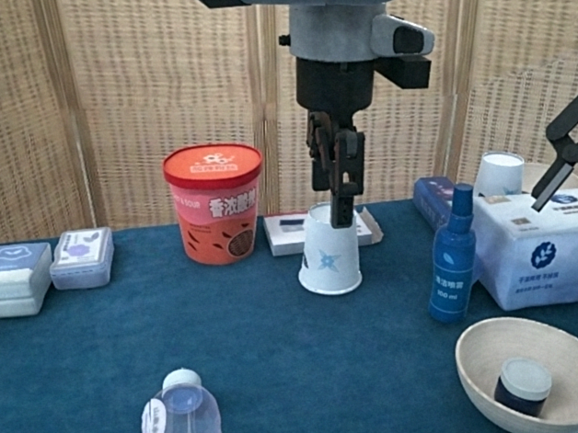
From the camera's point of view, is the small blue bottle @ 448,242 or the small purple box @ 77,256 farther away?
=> The small purple box is the farther one.
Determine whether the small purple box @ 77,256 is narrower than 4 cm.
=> No.
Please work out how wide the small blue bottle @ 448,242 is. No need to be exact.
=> Just about 4 cm.
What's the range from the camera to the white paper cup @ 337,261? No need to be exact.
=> Maybe 57 cm.
